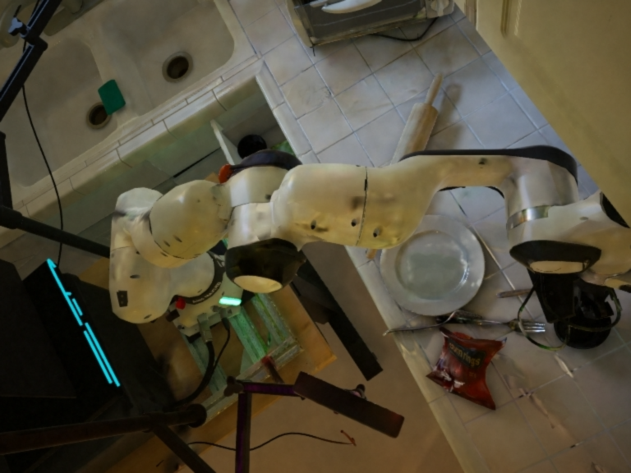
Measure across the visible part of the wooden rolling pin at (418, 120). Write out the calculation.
Real span ≈ 5.8 cm
Edges: (409, 116), (433, 126)
Span in the image = sqrt((433 - 409)^2 + (126 - 116)^2) = 26 px
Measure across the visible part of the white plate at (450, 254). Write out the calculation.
Real span ≈ 20.9 cm
Edges: (395, 300), (474, 235)
Span in the image = sqrt((474 - 395)^2 + (300 - 235)^2) = 102 px
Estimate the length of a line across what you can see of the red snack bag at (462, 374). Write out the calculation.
Real span ≈ 11.5 cm
Edges: (459, 396), (470, 336)
Span in the image = sqrt((470 - 459)^2 + (396 - 336)^2) = 61 px
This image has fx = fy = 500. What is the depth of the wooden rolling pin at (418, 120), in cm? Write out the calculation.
Distance from the camera = focal length * real span / span in the image = 500 * 5.8 / 26 = 111.5 cm
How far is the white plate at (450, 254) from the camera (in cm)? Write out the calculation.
Distance from the camera = focal length * real span / span in the image = 500 * 20.9 / 102 = 102.5 cm
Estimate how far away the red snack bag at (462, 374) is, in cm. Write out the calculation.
Distance from the camera = focal length * real span / span in the image = 500 * 11.5 / 61 = 94.3 cm
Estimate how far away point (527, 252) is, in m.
0.670
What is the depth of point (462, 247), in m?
1.043
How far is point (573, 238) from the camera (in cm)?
64.1
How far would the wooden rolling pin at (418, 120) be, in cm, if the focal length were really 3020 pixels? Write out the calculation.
Distance from the camera = focal length * real span / span in the image = 3020 * 5.8 / 26 = 673.7 cm
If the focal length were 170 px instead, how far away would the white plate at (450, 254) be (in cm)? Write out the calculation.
Distance from the camera = focal length * real span / span in the image = 170 * 20.9 / 102 = 34.8 cm
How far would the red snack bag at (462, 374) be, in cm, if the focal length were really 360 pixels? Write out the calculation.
Distance from the camera = focal length * real span / span in the image = 360 * 11.5 / 61 = 67.9 cm
